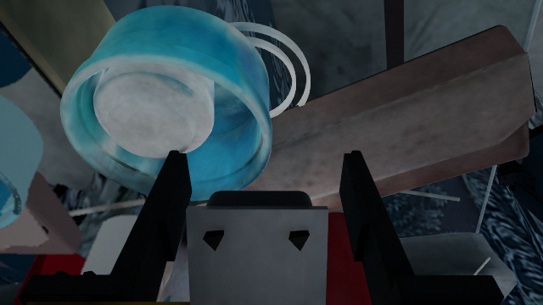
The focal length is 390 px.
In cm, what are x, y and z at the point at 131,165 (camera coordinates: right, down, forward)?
(-7.7, 0.7, 21.5)

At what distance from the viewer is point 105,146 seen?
0.673ft

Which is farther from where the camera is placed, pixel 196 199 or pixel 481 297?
pixel 196 199

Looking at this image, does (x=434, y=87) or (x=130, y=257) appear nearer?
(x=130, y=257)

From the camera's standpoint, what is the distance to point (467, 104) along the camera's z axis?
0.193 meters

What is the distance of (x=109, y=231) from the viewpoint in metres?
0.246

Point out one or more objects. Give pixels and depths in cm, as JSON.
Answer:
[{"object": "blue jar", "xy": [171, 80], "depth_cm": 16.9}]

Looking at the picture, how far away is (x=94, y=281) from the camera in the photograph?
10.5 centimetres

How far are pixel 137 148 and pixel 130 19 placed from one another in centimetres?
5.9

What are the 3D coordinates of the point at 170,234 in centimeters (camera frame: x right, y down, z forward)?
(-3.7, 3.0, 14.2)

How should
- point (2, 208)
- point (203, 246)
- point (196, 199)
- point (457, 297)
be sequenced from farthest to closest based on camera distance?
point (196, 199) > point (2, 208) > point (457, 297) > point (203, 246)

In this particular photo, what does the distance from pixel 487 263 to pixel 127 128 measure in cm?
28.9

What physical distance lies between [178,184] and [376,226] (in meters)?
0.076

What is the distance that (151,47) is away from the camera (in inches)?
5.96

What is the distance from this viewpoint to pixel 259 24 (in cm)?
19.4

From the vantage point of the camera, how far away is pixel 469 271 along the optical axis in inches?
12.06

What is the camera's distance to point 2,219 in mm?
174

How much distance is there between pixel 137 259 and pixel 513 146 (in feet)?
0.703
